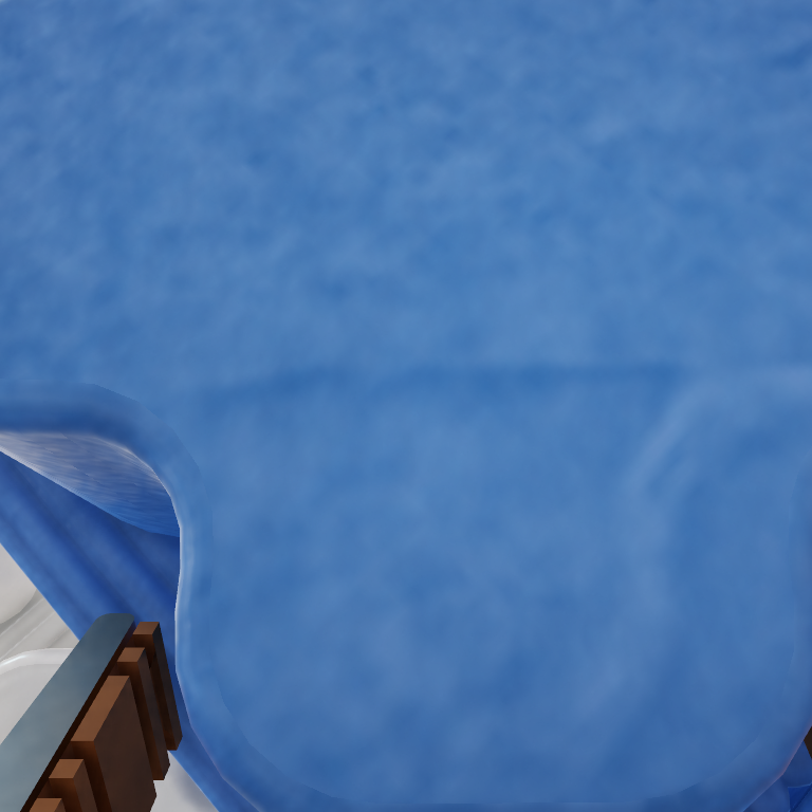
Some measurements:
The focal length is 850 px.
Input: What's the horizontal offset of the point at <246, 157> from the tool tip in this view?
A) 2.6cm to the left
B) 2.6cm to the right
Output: A
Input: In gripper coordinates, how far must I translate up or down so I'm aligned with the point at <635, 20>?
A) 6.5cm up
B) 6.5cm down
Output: A
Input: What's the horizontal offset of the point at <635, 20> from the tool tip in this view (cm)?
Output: 1.7cm to the right
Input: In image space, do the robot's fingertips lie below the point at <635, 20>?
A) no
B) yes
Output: B
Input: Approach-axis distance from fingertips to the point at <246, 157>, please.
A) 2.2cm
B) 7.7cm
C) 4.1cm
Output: A
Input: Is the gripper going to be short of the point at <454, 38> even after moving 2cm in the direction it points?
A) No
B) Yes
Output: B
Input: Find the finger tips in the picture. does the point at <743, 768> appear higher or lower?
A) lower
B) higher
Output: A
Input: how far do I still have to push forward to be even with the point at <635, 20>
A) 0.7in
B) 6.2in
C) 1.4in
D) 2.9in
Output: C
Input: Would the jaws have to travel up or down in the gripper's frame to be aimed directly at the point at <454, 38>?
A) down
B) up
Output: B
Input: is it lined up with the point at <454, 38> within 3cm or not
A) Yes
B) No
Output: B
